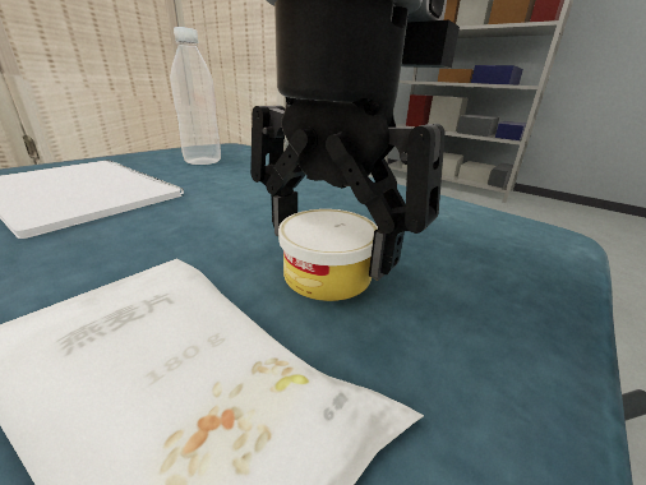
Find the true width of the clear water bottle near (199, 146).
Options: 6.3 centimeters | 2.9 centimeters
6.3 centimeters
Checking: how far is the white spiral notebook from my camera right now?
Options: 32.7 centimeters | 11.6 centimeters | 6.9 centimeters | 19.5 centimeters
32.7 centimeters
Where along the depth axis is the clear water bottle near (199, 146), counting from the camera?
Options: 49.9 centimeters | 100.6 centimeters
49.9 centimeters
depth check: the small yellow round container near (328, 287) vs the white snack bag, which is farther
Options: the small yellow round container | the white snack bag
the small yellow round container
